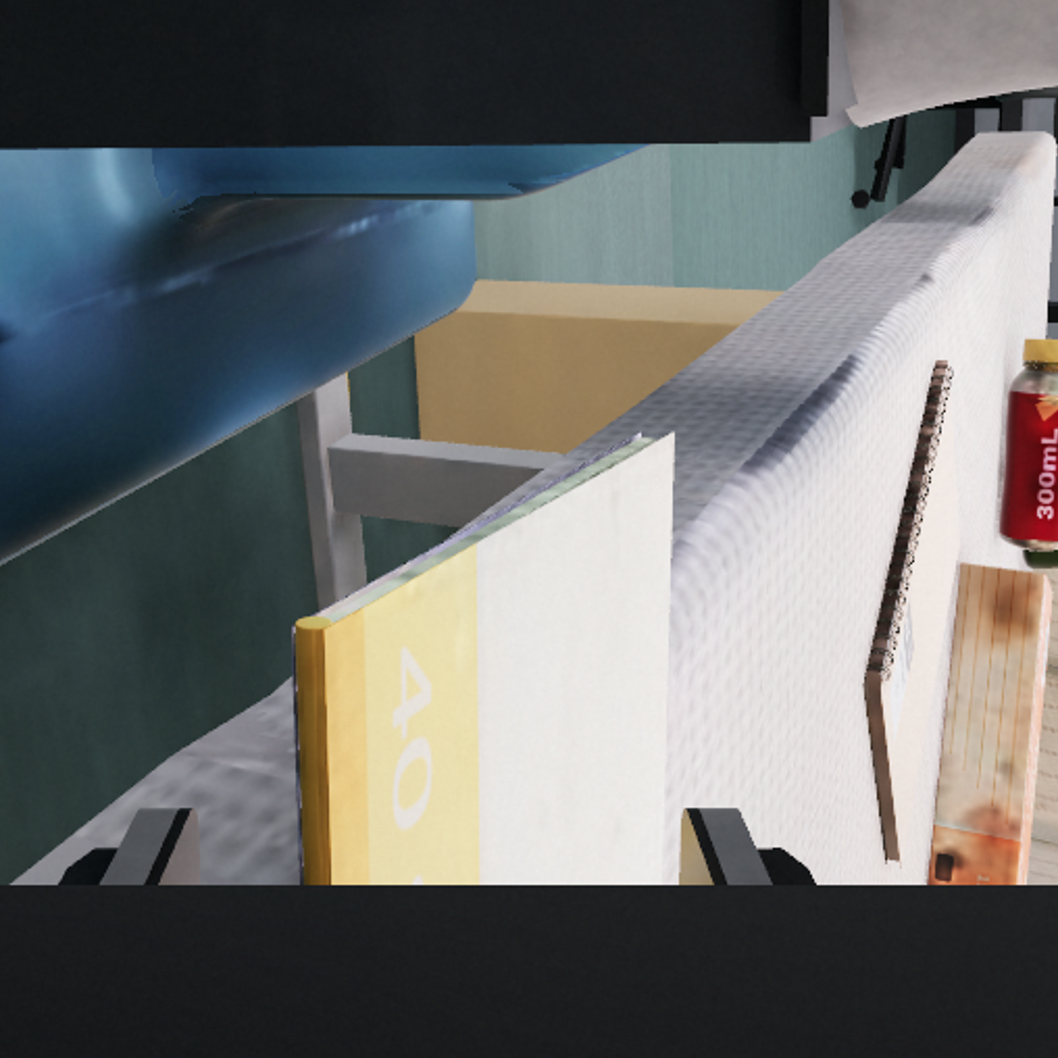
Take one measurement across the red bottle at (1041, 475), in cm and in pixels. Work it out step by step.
Real size ≈ 14.5 cm
Endpoints: (1036, 549), (1049, 362)
Apparent size = √((1049 - 1036)² + (549 - 362)²) = 187 px
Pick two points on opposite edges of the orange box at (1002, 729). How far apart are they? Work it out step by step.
Real size ≈ 5.9 cm
Endpoints: (943, 723), (1039, 733)
Apparent size = √((1039 - 943)² + (733 - 723)²) = 97 px
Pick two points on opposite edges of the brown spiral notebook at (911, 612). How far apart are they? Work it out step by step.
Real size ≈ 22.1 cm
Endpoints: (877, 805), (951, 390)
Apparent size = √((951 - 877)² + (805 - 390)²) = 422 px
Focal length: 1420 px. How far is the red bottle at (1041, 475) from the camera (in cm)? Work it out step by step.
Distance = focal length · real size / apparent size = 1420 · 14.5 / 187 = 110.1 cm
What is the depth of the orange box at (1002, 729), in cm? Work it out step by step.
Distance = focal length · real size / apparent size = 1420 · 5.9 / 97 = 86.4 cm
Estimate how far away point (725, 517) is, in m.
0.43
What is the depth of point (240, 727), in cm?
31.6
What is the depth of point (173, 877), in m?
0.17
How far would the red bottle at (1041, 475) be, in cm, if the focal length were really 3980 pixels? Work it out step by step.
Distance = focal length · real size / apparent size = 3980 · 14.5 / 187 = 308.6 cm
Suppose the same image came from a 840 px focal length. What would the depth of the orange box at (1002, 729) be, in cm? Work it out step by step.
Distance = focal length · real size / apparent size = 840 · 5.9 / 97 = 51.1 cm
